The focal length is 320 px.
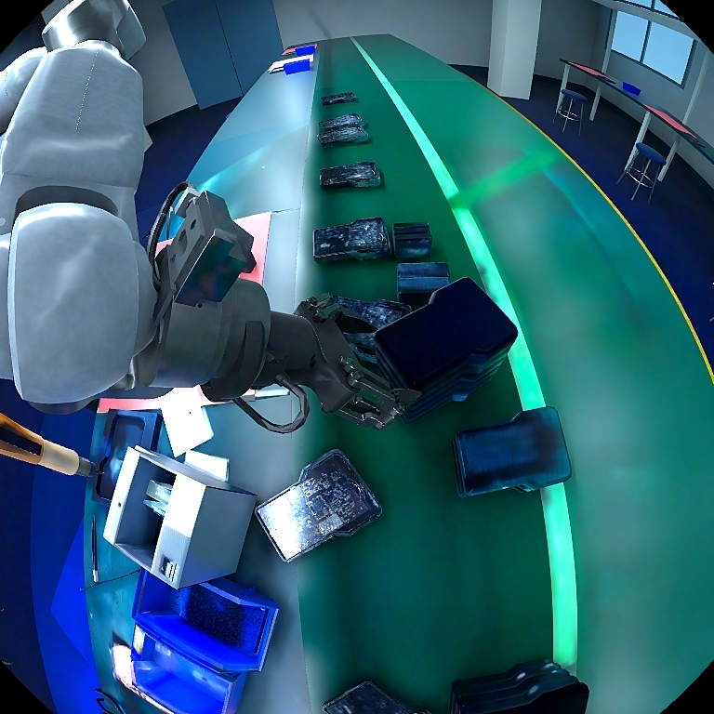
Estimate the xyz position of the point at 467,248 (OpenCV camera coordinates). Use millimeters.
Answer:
(214, -210, 578)

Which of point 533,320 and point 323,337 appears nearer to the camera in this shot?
point 323,337

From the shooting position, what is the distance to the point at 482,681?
0.236 m

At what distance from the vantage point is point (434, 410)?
0.432 m

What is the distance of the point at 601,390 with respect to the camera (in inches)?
16.42

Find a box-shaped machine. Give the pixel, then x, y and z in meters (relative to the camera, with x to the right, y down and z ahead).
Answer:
(178,532), at (-0.181, 0.177, 0.258)

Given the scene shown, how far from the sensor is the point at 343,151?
0.816 m

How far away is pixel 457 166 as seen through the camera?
0.727 meters

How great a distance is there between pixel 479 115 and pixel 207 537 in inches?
55.78

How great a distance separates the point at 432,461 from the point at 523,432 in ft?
0.414

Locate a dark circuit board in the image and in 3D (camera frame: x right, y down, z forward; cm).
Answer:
(356, 240), at (-0.1, -22.2, 58.6)

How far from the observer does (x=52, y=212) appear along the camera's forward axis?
0.077 meters

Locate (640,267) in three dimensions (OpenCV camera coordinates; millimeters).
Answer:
(657, -208, 524)

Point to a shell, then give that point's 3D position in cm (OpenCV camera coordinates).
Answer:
(433, 350), at (7.8, -0.6, 32.2)

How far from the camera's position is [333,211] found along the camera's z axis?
67.0 centimetres

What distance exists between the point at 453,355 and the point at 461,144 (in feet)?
2.713

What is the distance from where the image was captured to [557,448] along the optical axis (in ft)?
1.103

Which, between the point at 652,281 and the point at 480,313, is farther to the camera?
the point at 652,281

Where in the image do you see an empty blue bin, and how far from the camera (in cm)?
(145, 650), 27.1 cm

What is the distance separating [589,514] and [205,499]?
493mm

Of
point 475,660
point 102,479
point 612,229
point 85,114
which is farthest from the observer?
point 612,229

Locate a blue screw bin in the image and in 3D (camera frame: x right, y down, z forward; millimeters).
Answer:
(153, 589), at (-283, 324, 303)
